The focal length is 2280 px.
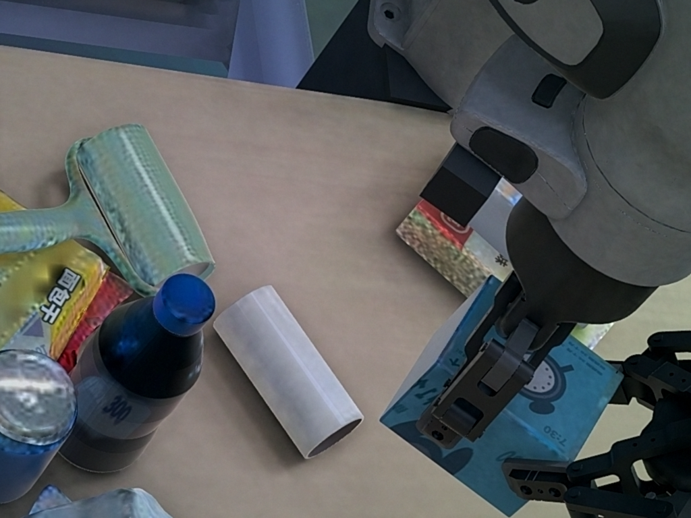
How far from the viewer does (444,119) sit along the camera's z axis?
5.203 feet

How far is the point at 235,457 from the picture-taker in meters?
1.38

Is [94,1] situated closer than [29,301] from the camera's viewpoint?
No

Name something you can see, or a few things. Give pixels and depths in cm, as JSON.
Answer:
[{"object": "white paper roll", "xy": [270, 346], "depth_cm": 137.8}, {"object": "green lint roller", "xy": [147, 193], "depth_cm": 138.6}]

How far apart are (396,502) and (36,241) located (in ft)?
0.91

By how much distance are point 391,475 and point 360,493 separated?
0.087ft

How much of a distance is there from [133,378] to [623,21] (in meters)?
0.42

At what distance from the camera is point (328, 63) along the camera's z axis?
1720 millimetres

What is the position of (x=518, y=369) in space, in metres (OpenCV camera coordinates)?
(0.079, 0.050, 1.036)

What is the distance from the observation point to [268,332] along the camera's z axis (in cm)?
138.0

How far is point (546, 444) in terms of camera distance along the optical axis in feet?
3.65

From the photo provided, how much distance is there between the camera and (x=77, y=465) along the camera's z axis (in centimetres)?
131.8

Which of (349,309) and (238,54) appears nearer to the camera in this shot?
(349,309)

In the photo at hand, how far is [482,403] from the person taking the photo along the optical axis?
105.4cm

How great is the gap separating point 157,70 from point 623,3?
2.071ft

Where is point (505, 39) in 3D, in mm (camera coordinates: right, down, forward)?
(108, -148, 1539)

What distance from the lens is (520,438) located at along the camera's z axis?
3.671ft

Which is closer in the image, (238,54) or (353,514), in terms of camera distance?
(353,514)
